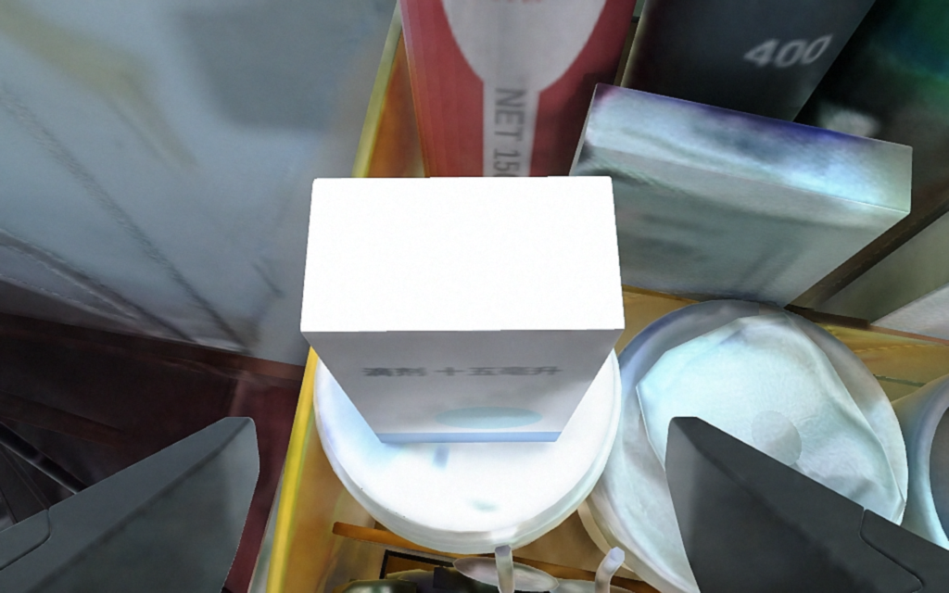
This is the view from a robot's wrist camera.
Relative to the end effector, the grey box at (x=698, y=169) falls on the right.
Horizontally, the surface at (x=596, y=98) is offset from the gripper to the right.
Pointing the fingers straight at the surface at (x=505, y=141) calls for a shift of 1.1cm to the right and 3.5cm up.
Looking down the gripper's axis, the fingertips are behind the grey box at (x=698, y=169) by 6.5cm.
